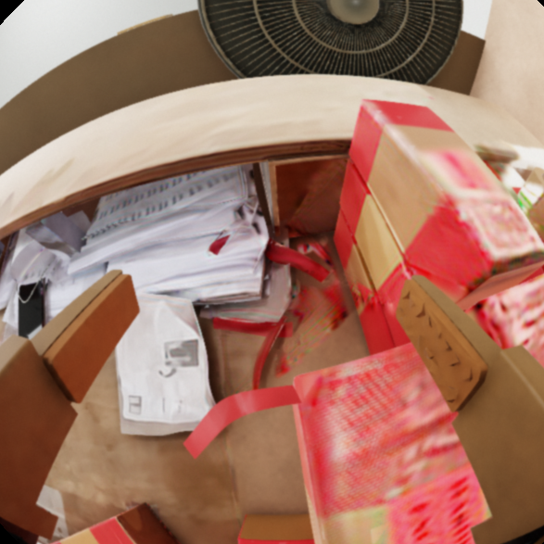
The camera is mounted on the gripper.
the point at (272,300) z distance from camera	30.5 centimetres
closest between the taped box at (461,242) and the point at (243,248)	The taped box at (461,242)
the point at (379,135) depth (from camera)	17.6 centimetres
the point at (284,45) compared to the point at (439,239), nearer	The point at (439,239)
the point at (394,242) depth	18.9 centimetres
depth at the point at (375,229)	21.8 centimetres
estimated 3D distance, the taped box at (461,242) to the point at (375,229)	10.8 centimetres
